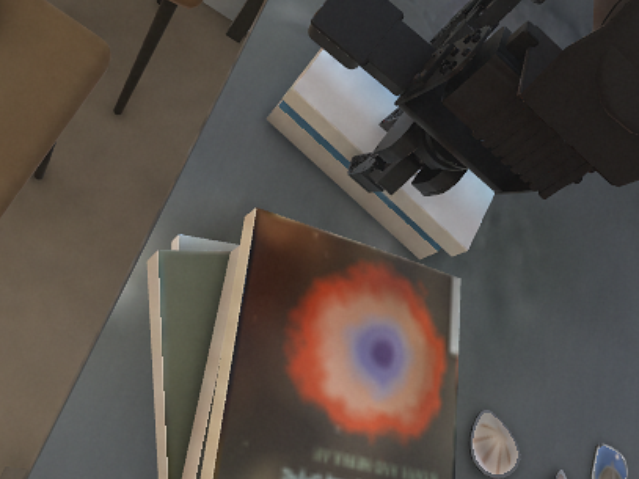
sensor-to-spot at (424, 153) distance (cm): 45.5
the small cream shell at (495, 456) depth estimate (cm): 65.8
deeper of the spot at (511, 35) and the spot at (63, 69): spot at (63, 69)
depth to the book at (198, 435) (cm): 39.1
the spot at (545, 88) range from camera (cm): 29.6
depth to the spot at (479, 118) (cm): 36.8
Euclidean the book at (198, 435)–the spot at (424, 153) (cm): 24.0
